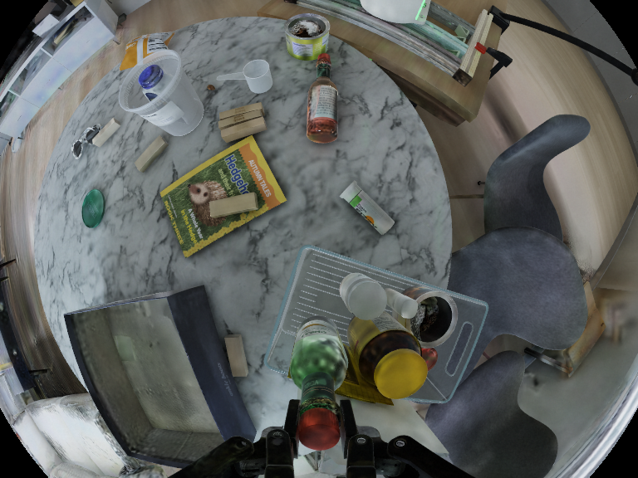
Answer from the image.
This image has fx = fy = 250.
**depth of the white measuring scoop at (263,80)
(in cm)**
I'd estimate 36 centimeters.

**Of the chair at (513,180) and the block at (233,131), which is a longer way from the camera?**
The chair, it's more distant.

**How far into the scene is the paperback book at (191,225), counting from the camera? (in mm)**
Roughly 373 millimeters.

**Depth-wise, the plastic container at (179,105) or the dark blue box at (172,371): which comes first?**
It's the plastic container.

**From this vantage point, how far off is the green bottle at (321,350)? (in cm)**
I'd say 18 centimeters.

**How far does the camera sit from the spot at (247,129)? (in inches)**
Looks like 14 inches.

